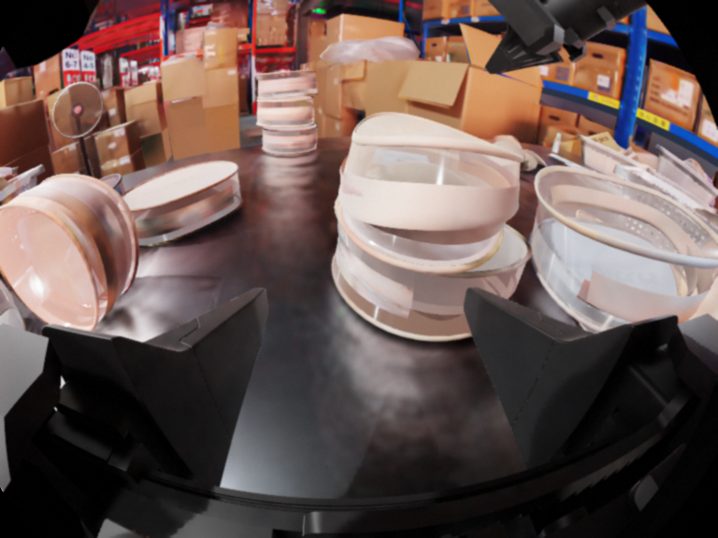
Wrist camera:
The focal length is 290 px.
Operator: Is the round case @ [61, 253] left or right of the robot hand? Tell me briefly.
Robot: Confirmed: left.
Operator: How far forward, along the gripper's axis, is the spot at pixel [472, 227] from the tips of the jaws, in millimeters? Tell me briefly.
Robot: The spot at pixel [472, 227] is 29 mm ahead.
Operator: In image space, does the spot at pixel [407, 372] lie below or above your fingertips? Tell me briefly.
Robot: In the photo, the spot at pixel [407, 372] is below the fingertips.
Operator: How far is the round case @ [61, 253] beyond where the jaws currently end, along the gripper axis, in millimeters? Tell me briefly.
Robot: 28 mm along the approach axis.
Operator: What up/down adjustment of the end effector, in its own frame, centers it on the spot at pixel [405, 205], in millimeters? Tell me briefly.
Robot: Move 30 mm up.
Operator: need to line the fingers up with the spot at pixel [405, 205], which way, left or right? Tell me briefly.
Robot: For the spot at pixel [405, 205], it's right.
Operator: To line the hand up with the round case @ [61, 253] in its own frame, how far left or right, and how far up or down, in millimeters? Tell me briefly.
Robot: Go 205 mm left and 17 mm up.
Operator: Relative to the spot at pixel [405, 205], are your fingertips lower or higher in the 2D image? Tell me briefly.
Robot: The fingertips are lower in the 2D image.
